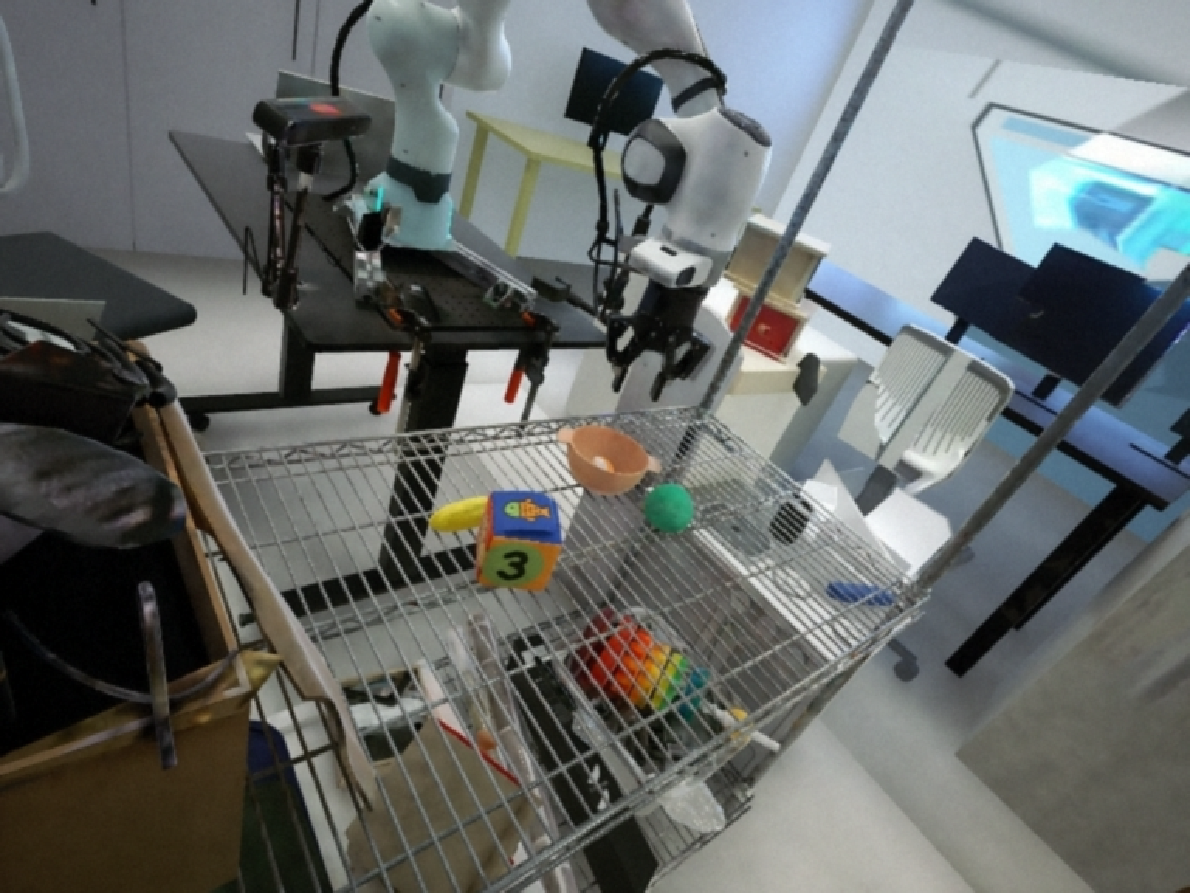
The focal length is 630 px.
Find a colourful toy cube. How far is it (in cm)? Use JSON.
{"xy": [507, 558], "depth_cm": 65.8}
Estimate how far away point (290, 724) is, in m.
0.90
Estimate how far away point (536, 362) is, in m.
1.16
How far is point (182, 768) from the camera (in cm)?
30.6
